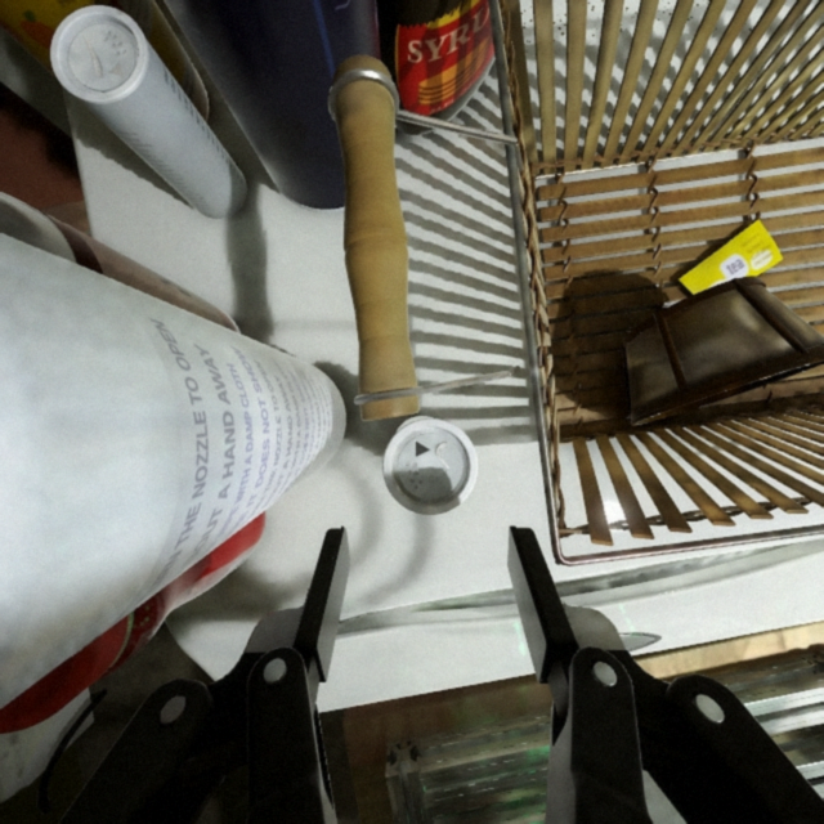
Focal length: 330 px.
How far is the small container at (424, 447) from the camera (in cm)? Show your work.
True size ≈ 4.2 cm
Edges: (408, 509), (451, 423)
Size in the image = √((451 − 408)² + (509 − 423)²) = 96 px
Distance = focal length × true size / size in the image = 330 × 4.2 / 96 = 14.4 cm
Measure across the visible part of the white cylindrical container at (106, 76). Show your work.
True size ≈ 3.8 cm
Edges: (125, 141), (180, 86)
Size in the image = √((180 − 125)² + (141 − 86)²) = 78 px
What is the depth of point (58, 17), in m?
0.148
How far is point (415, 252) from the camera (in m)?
0.231
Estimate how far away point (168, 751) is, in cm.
6.1
